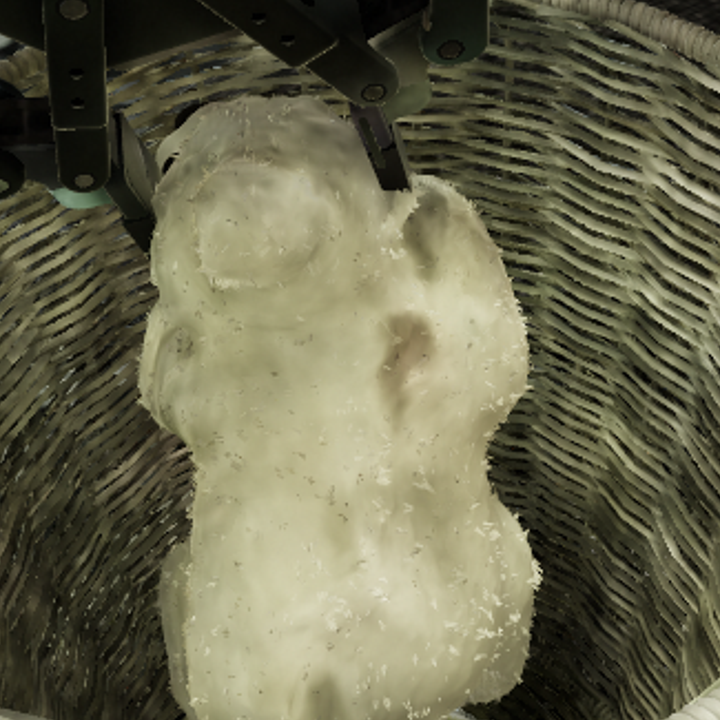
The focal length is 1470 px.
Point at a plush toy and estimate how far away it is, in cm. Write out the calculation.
Location: (362, 466)
Opposite edges: (182, 439), (507, 420)
Size in pixels = √((507 − 182)² + (439 − 420)²) = 326 px
Actual size ≈ 8.1 cm
Distance = focal length × actual size ÷ size in pixels = 1470 × 8.1 ÷ 326 = 36.5 cm
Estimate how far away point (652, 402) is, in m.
0.47
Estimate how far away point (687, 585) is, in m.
0.47
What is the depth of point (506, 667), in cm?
38.7
